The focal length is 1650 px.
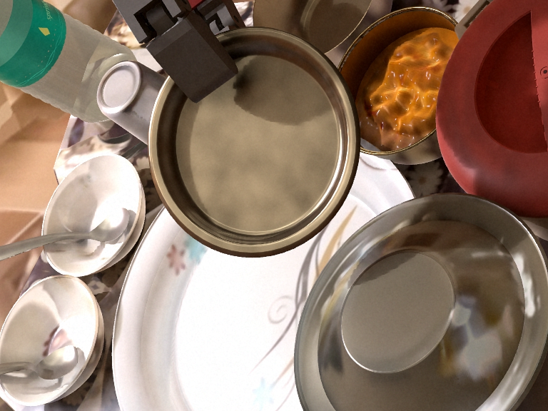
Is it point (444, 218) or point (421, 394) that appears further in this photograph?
point (444, 218)

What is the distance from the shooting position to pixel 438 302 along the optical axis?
1.029 meters

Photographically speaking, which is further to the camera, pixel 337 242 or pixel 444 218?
pixel 337 242

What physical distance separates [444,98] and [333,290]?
0.156 meters

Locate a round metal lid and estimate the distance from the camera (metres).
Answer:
(239, 177), 1.086 metres

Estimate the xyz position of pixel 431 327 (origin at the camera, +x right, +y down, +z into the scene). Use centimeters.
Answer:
(9.8, 7.6, 102.4)

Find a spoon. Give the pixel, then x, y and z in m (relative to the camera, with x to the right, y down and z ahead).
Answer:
(49, 365), at (-0.191, 0.137, 1.410)

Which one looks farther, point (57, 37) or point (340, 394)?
point (57, 37)

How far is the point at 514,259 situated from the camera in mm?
1044

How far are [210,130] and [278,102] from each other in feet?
0.171

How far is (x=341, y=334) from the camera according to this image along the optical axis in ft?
3.485

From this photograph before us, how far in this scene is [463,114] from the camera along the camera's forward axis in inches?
44.28

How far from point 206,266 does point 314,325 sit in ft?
0.837

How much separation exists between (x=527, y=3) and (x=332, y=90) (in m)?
0.167

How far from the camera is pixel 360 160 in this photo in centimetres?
126.4

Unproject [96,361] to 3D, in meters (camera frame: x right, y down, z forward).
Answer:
(-0.147, 0.129, 1.368)

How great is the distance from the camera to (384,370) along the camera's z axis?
1.030m

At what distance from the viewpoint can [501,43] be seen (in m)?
1.135

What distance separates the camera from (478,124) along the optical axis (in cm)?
111.3
